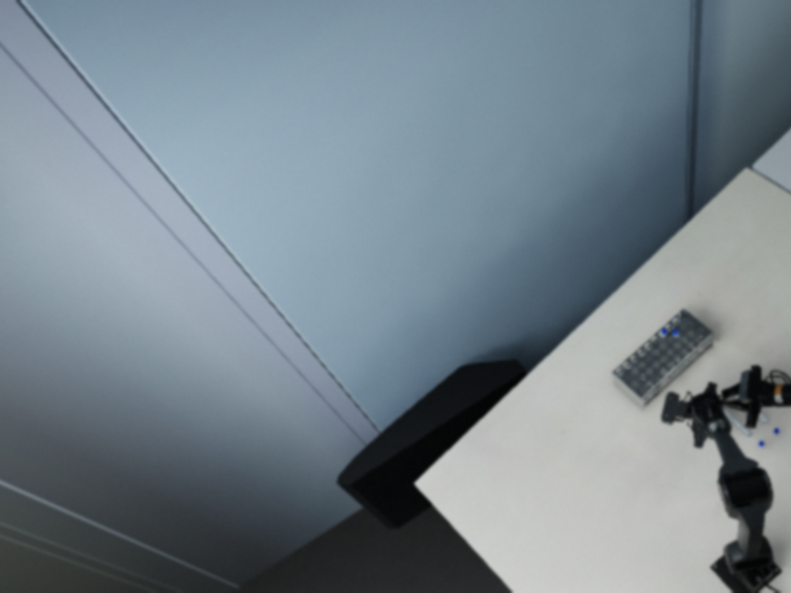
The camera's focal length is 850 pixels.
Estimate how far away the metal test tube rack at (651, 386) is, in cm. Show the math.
Real size ≈ 28.7 cm
Opposite edges: (624, 393), (702, 322)
Apparent size = √((702 - 624)² + (393 - 322)²) = 105 px
Distance = focal length × real size / apparent size = 850 × 28.7 / 105 = 232.3 cm
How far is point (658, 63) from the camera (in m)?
2.422
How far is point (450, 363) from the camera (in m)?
2.765
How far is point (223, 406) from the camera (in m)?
2.209
